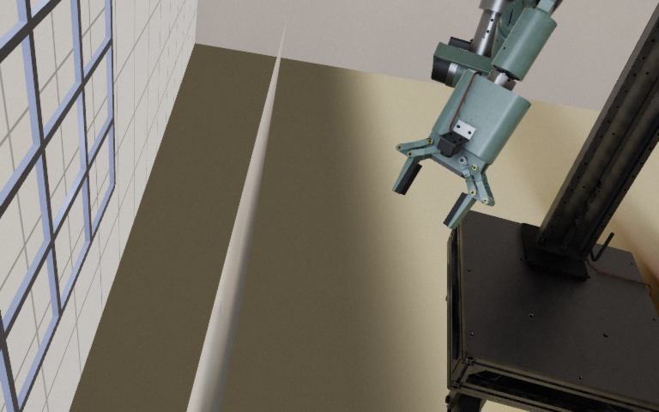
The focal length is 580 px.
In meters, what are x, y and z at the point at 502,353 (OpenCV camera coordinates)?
(0.391, 0.333, 1.323)

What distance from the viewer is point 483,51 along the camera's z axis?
1.029 metres

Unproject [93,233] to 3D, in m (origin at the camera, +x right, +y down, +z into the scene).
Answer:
(-0.193, 0.023, 0.479)

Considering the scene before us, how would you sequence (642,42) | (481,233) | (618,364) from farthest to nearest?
(481,233), (618,364), (642,42)

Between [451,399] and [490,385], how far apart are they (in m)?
0.181

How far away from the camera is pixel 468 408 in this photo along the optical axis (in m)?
1.469

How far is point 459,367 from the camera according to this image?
4.378 feet

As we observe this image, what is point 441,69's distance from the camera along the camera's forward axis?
1.050 metres

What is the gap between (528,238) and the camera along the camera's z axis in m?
1.684

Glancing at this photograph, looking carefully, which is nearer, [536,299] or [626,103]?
[626,103]

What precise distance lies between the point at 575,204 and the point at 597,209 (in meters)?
0.060

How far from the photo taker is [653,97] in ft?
4.374

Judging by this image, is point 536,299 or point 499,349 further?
point 536,299

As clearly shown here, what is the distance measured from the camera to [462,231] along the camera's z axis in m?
1.673

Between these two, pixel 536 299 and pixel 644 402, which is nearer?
pixel 644 402

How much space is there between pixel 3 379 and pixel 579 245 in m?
1.566

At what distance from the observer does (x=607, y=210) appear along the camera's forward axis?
4.972 feet

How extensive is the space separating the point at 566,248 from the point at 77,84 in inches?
58.56

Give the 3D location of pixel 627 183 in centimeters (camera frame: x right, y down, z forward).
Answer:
(74.2, -5.7, 145.4)

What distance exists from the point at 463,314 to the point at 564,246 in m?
0.398

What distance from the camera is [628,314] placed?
1.522 m

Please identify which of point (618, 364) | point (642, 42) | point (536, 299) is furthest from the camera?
point (536, 299)

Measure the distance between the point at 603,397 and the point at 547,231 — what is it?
1.457ft
